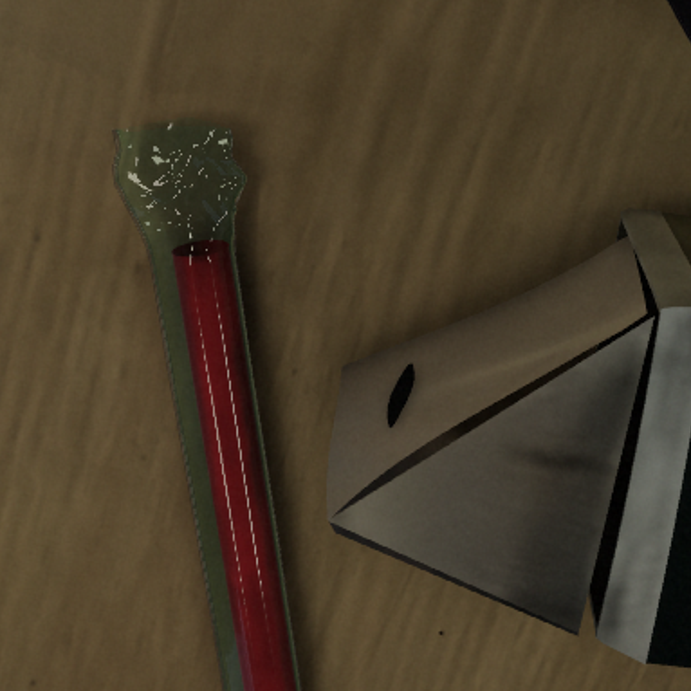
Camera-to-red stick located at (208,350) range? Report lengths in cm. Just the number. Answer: 32.7
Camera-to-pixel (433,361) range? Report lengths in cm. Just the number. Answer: 31.6
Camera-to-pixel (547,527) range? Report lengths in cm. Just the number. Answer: 28.4
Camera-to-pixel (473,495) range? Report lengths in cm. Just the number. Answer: 28.2
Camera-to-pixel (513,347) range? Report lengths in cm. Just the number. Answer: 29.7
